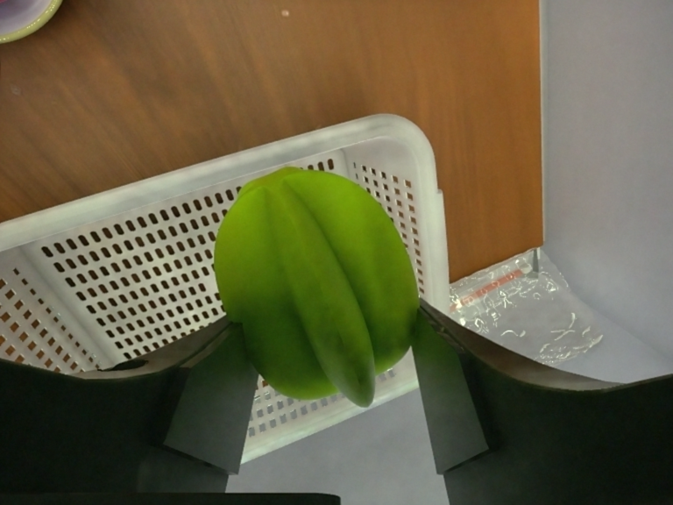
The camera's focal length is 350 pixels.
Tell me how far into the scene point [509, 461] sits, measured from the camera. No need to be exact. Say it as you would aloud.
seven centimetres
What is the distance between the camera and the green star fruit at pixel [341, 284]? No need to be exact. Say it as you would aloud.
ten centimetres
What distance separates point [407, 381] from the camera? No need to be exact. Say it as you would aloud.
thirty-four centimetres
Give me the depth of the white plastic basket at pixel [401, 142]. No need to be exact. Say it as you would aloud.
twenty-three centimetres
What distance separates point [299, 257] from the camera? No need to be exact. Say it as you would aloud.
nine centimetres
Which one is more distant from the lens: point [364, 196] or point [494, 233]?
point [494, 233]
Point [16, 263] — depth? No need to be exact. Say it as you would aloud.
twenty-seven centimetres
